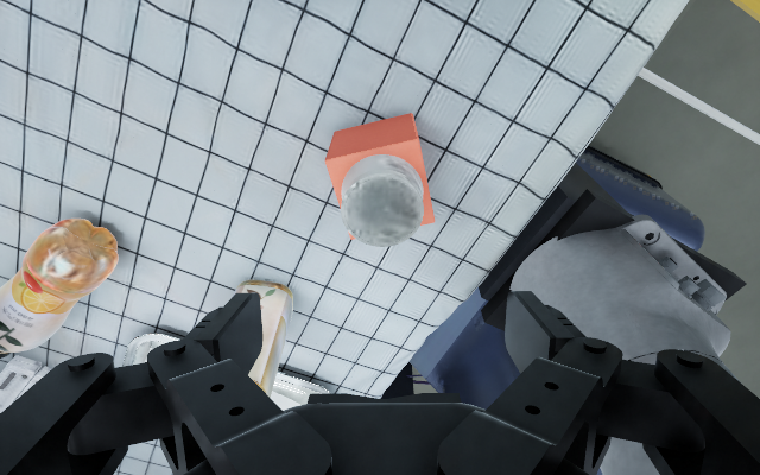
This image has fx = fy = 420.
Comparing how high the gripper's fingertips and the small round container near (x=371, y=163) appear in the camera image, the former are lower.
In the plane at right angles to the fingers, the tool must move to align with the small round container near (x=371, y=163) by 0.3in to the left and 1.7in up.
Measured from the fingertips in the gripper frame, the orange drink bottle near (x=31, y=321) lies 13.2in to the left, 4.4in down and 9.0in forward.
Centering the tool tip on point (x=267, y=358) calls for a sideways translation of 3.9in to the left.
